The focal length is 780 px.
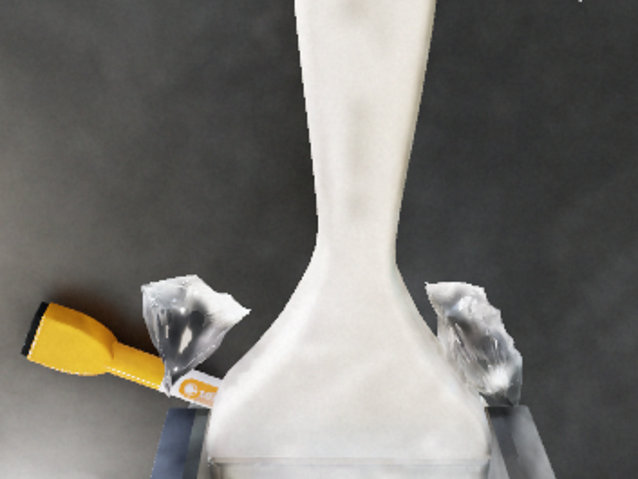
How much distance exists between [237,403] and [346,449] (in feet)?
0.067

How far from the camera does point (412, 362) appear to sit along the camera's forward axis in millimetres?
124

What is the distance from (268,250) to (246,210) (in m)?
0.015

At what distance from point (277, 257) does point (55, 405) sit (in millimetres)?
100

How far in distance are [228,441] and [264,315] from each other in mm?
128

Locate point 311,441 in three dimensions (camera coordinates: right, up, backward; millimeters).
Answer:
(-1, -34, -131)

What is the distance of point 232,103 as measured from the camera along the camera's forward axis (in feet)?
0.736

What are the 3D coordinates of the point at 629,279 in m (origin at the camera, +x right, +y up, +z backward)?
(0.101, -0.013, -0.253)

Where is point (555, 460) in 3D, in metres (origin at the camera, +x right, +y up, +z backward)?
(0.089, -0.082, -0.290)

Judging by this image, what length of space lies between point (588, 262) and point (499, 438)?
5.35 inches

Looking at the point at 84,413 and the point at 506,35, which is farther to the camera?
the point at 84,413

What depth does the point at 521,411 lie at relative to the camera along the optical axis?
0.445 feet

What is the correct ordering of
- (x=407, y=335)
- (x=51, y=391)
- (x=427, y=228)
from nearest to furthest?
(x=407, y=335) → (x=427, y=228) → (x=51, y=391)

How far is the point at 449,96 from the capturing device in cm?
22.4

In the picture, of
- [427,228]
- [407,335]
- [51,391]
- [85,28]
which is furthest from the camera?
[51,391]

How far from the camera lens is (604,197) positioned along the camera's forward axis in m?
0.240

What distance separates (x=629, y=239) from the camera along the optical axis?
0.246 meters

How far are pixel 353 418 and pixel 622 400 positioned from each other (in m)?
0.182

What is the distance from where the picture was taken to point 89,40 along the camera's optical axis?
0.708 feet

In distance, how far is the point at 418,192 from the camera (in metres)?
0.238

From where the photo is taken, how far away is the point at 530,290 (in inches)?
10.04

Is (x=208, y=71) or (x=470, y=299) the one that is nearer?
(x=470, y=299)
